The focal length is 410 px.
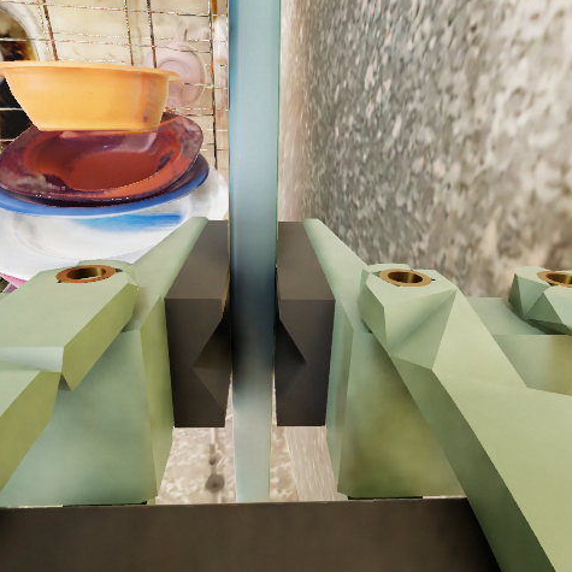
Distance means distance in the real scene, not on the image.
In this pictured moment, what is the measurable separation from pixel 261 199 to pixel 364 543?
0.170 feet

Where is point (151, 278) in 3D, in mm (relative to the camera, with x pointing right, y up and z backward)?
(-19, 1, -58)

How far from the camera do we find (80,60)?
0.565m

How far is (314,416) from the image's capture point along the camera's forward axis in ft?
0.205

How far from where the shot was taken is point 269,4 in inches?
2.39

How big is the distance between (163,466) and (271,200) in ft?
0.137

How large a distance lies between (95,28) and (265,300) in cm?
67.0

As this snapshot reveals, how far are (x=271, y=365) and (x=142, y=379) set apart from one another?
1.32 inches

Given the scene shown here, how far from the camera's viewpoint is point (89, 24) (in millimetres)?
566

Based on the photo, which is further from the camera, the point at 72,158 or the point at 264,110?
the point at 72,158

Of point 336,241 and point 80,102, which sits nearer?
point 336,241

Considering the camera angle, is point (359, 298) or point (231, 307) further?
point (231, 307)

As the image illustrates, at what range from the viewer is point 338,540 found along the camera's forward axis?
2.2 cm

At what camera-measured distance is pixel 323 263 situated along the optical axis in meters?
0.069

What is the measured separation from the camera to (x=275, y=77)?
62mm

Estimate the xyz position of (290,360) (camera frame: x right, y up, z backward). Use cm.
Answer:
(0.1, -1.2, -6.7)

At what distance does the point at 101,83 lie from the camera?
0.337 meters
